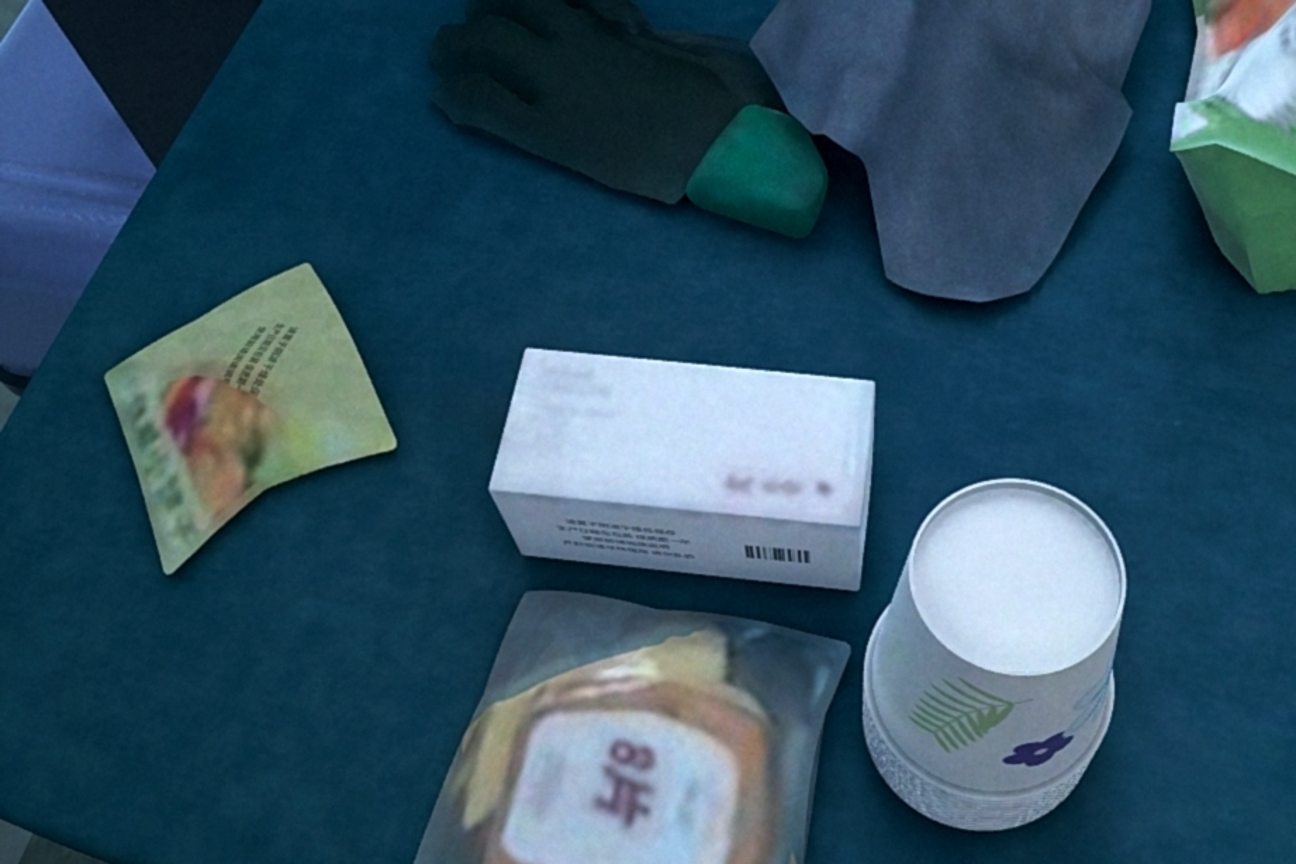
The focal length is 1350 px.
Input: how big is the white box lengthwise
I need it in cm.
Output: 13.1 cm.
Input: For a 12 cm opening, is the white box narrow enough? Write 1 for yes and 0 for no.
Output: 1
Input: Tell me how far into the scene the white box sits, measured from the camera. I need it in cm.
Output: 45.9 cm.
